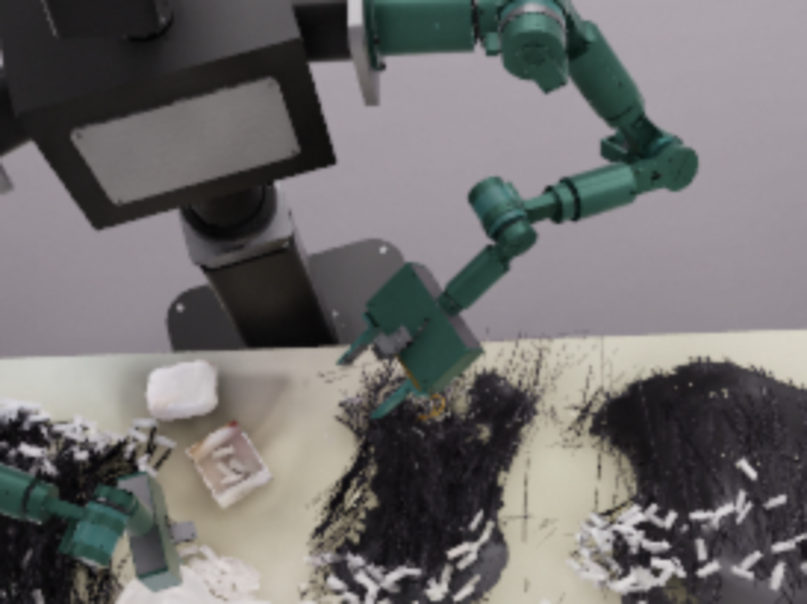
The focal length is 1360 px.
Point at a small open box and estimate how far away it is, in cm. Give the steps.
Location: (225, 434)
Endpoints: (212, 436), (247, 494)
Size in pixels = √((247 − 212)² + (494 − 436)²) = 68 px
True size ≈ 10.8 cm
Depth = focal length × true size / size in pixels = 1360 × 10.8 / 68 = 216.0 cm
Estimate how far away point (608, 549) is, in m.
1.972
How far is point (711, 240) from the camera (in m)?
3.021
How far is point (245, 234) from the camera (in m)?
1.886
